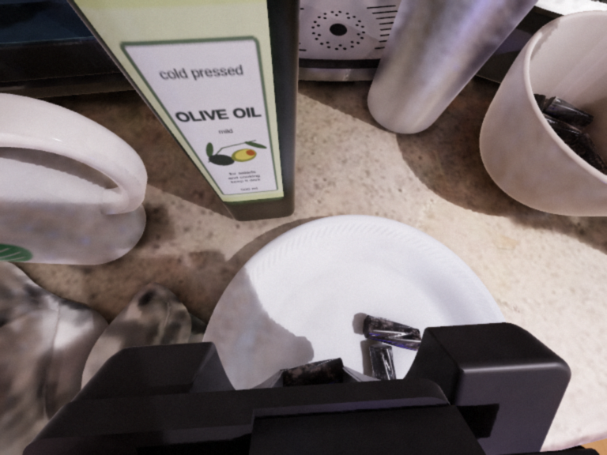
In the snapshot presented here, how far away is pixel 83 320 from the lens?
17.1 cm

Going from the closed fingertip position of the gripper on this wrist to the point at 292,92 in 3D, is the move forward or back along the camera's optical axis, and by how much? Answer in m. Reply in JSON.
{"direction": "back", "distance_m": 0.060}

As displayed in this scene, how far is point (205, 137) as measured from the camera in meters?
0.096

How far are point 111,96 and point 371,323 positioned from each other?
1.026 feet

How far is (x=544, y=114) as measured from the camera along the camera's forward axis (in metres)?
0.225

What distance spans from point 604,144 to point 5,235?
43.0 cm

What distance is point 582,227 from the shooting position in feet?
0.712

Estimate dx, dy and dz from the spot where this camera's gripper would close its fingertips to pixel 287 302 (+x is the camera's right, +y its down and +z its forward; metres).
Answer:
(-0.017, -0.031, 0.038)

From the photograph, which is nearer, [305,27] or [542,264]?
[542,264]

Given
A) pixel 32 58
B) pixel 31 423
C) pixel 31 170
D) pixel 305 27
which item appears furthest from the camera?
pixel 305 27

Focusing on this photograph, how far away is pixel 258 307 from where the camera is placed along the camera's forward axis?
17.1 cm

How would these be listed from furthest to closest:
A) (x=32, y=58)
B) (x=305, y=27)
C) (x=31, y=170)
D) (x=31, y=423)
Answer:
(x=305, y=27), (x=32, y=58), (x=31, y=423), (x=31, y=170)

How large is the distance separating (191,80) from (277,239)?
0.118 meters

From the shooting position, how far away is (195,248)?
0.653ft

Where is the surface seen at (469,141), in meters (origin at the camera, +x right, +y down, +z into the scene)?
(0.163, -0.085, 0.237)

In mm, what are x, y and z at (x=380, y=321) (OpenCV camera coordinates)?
(55, 67, 172)

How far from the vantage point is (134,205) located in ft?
0.450

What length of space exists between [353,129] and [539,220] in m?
0.187

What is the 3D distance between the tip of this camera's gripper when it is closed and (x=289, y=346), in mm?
34

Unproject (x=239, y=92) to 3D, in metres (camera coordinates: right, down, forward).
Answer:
(-0.021, -0.043, 0.077)

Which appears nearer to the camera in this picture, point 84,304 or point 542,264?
point 84,304

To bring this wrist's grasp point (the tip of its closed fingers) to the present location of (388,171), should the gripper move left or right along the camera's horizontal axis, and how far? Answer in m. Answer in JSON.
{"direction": "right", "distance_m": 0.074}

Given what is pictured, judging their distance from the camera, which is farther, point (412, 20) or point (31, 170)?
point (412, 20)

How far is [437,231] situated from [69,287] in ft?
0.992

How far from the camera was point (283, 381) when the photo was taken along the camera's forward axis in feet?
0.447

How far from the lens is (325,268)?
0.626ft

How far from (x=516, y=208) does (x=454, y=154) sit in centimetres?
7.3
